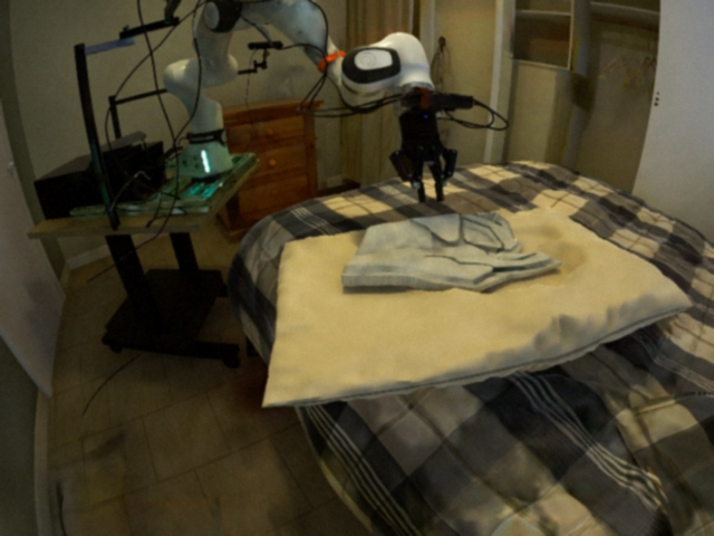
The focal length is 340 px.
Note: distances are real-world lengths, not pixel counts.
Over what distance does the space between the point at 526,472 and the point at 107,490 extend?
1.29 meters

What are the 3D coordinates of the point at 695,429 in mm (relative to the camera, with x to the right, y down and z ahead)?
(478, 228, 274)

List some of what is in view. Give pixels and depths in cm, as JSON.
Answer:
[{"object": "dresser drawer", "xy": [234, 139], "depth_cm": 189.1}, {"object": "cream pillow", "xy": [320, 332], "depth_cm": 41.3}, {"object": "towel", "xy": [443, 267], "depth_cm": 51.4}]

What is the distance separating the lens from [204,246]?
7.260 feet

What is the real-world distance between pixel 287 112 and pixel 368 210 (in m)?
1.41

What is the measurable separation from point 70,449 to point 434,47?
2.89 metres

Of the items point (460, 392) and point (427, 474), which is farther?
point (460, 392)

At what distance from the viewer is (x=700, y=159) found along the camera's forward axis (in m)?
0.90

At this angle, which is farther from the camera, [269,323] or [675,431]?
[269,323]

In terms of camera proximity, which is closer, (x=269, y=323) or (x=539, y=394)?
(x=539, y=394)

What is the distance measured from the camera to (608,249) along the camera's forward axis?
0.52 m

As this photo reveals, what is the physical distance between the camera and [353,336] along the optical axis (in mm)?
398

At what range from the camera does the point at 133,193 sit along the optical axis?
889mm

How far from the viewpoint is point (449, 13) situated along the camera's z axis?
66.05 inches

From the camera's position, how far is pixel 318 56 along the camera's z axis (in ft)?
2.18

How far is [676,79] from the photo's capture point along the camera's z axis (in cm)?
85.7

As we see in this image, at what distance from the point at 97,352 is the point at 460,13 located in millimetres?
2767

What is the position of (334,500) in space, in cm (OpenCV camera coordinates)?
(-7.0, 71.4, 88.5)
